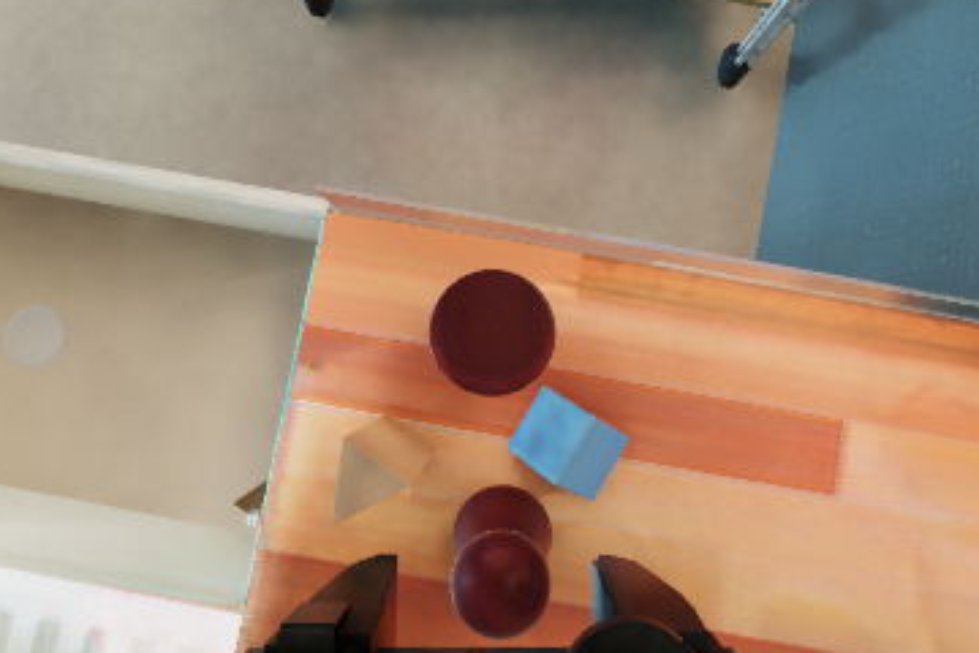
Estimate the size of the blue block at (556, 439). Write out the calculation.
Actual span ≈ 4.1 cm
Edge pixels: (523, 419), (611, 473)
Apparent span = √((611 − 523)² + (473 − 419)²) = 103 px
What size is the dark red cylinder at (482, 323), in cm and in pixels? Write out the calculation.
Actual span ≈ 4.0 cm
Edge pixels: (447, 288), (536, 378)
Apparent span = √((536 − 447)² + (378 − 288)²) = 127 px
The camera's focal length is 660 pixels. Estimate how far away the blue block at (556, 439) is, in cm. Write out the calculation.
Distance = focal length × actual span / apparent span = 660 × 4.1 / 103 = 26.3 cm
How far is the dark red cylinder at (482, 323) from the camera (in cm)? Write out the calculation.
Distance = focal length × actual span / apparent span = 660 × 4.0 / 127 = 20.8 cm
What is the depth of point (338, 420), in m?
0.27
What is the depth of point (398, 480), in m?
0.19
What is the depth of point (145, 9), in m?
0.84
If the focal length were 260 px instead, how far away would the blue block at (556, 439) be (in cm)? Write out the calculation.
Distance = focal length × actual span / apparent span = 260 × 4.1 / 103 = 10.3 cm
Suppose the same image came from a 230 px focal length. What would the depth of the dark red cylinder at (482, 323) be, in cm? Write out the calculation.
Distance = focal length × actual span / apparent span = 230 × 4.0 / 127 = 7.2 cm
